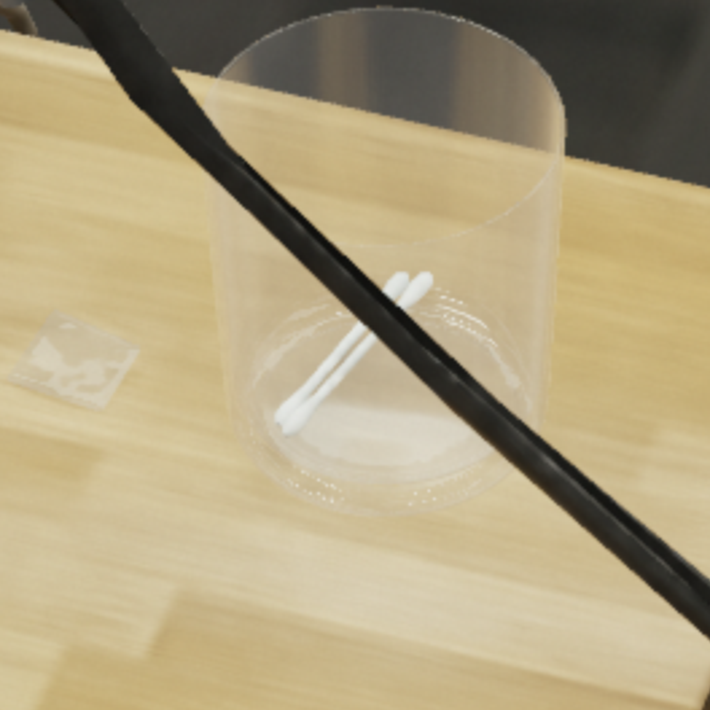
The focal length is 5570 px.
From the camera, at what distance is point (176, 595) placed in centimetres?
135.3

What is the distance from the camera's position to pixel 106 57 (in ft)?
2.565

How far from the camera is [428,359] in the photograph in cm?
82.2

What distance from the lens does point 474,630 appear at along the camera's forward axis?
1342 millimetres

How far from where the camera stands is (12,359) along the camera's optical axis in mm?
1415

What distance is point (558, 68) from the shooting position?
103.60 inches

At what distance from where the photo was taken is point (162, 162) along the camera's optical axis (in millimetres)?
1468

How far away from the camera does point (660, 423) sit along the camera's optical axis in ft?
4.571

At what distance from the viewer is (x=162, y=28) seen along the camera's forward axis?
2.658 metres

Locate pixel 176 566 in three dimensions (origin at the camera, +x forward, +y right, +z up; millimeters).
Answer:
(1360, -44, -52)
